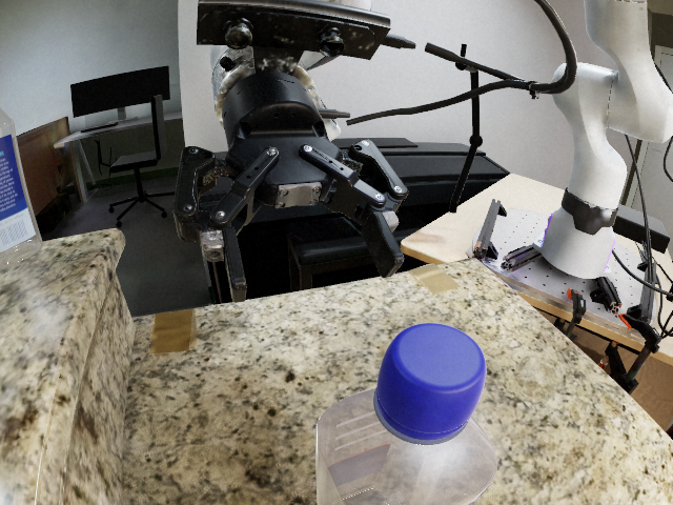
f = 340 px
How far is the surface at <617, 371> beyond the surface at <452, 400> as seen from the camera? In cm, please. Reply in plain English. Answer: About 38.2 centimetres.
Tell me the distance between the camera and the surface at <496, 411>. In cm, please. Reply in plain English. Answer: About 25.9 centimetres from the camera.
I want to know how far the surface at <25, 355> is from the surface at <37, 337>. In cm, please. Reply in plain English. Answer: It comes to 1.7 centimetres.
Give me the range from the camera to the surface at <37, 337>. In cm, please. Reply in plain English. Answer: It's about 15.6 centimetres away.
